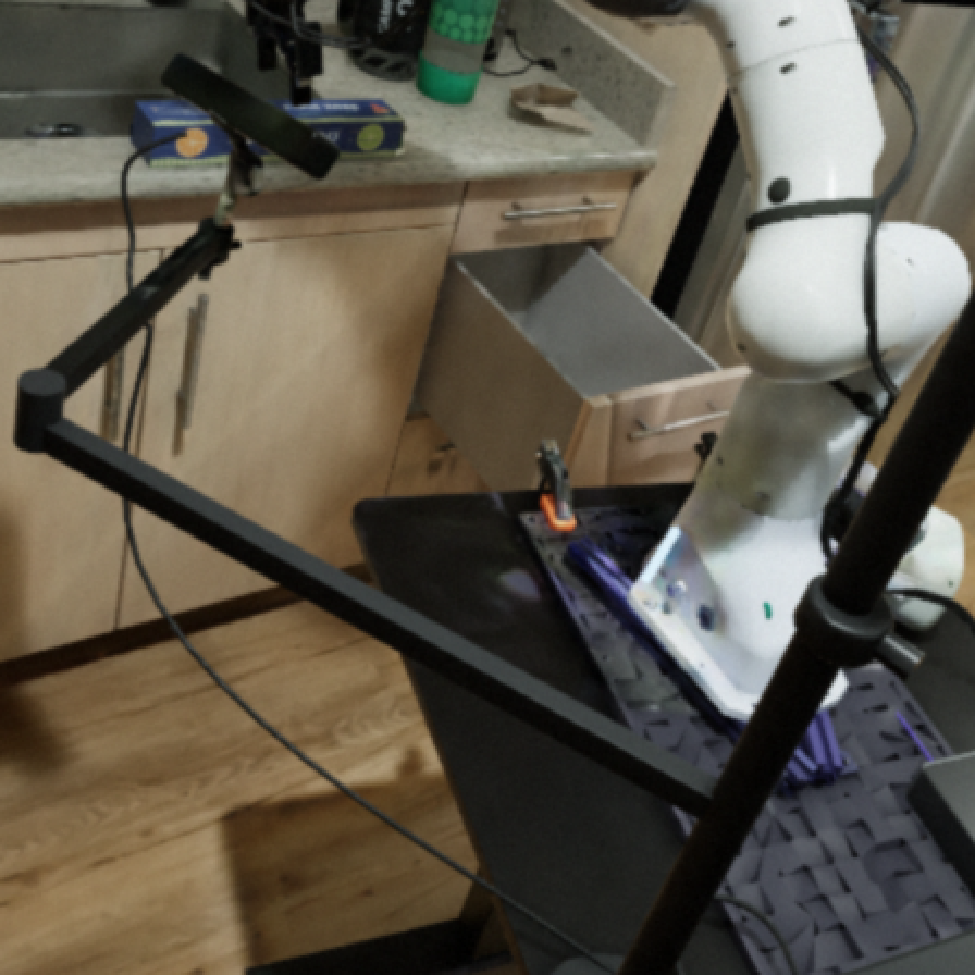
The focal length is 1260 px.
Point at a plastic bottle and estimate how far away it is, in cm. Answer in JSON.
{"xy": [449, 81], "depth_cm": 173.4}
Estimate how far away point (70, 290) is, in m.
1.427
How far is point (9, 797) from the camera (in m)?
1.656
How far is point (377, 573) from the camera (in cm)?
112.6
